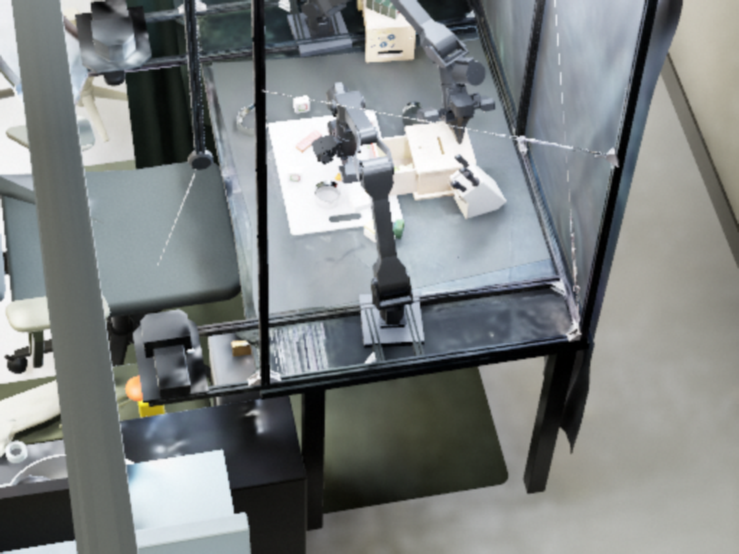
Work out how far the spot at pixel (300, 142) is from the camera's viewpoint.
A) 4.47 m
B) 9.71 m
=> A)
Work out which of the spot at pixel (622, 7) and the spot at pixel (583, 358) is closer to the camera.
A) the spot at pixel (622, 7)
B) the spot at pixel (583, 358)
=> A)
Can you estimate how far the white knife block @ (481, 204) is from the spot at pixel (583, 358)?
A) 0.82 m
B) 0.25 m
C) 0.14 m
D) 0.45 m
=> D)
